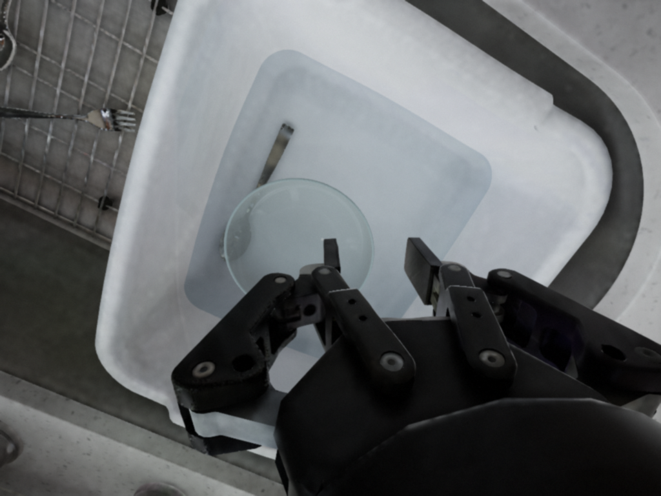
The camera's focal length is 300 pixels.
How far from the camera would you say the point at (73,172) is?
1) 8.9 centimetres 2) 14.9 centimetres 3) 24.8 centimetres 4) 41.4 centimetres
4
I'm wondering how far the fork near (99,116) is from the sink grid near (162,6).
1) 21.0 centimetres 2) 10.3 centimetres 3) 30.0 centimetres 4) 14.7 centimetres
4
Find the depth of the sink grid near (162,6).
1) 32.2 centimetres 2) 64.5 centimetres
1
